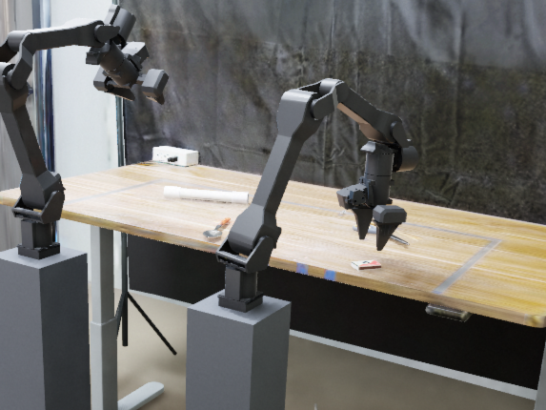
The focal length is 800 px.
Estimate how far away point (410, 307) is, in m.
2.472
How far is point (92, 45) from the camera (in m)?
1.670
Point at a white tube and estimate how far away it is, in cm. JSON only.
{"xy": [171, 193], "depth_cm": 220.8}
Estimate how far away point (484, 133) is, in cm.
226.2
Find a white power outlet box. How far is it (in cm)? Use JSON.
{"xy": [183, 159], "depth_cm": 264.1}
